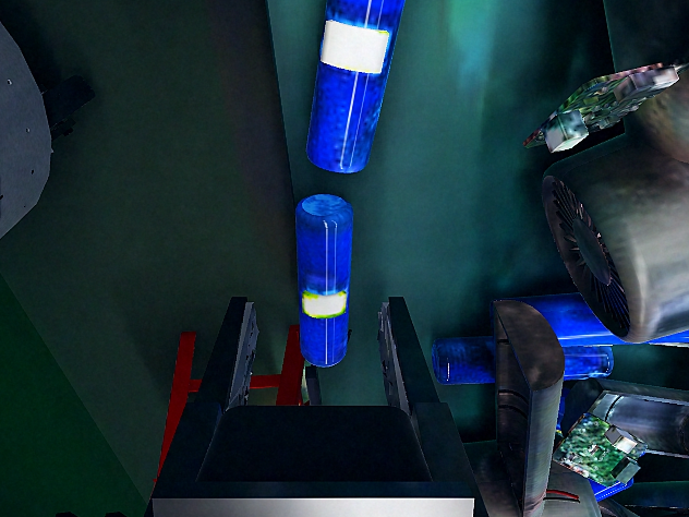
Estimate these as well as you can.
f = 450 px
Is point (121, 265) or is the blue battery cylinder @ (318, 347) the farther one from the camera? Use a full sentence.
Out of point (121, 265) and the blue battery cylinder @ (318, 347), the one further from the camera is point (121, 265).
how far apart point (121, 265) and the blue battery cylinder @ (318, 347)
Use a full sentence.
The vector from point (121, 265) to the blue battery cylinder @ (318, 347) has a length of 1.058 m.
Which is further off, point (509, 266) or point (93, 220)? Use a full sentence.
Comparing point (93, 220) and point (509, 266), the more distant object is point (93, 220).
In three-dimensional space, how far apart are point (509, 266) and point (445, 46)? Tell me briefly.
Straight-line distance, point (509, 266) to point (445, 46): 0.079 m.
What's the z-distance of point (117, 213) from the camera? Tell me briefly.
The depth at point (117, 213) is 0.979 m.
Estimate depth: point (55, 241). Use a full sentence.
From the viewpoint of this photo, point (55, 241) is 1.015 m away.
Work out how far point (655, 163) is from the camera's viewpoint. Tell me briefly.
In camera coordinates, point (655, 163) has a depth of 0.102 m.
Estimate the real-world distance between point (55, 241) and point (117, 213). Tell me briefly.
The distance of point (55, 241) from point (117, 213) is about 0.184 m.
